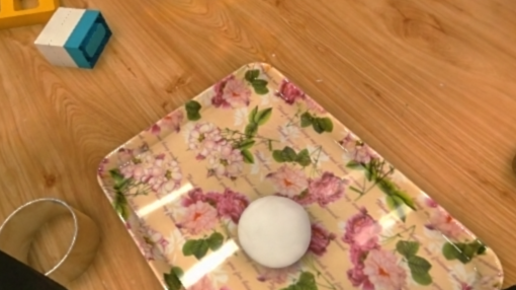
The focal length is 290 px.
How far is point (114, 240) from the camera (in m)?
0.27
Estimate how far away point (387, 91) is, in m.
0.31
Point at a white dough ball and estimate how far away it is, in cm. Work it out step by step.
Pixel: (280, 233)
Opposite edges: (238, 231), (310, 231)
Span in pixels = 310 - 238 = 72 px
Real span ~ 5.7 cm
Distance from the camera = focal length * real span / span in pixels = 290 * 5.7 / 72 = 23.0 cm
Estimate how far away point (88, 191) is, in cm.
29.4
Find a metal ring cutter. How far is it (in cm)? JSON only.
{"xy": [29, 216], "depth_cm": 26.4}
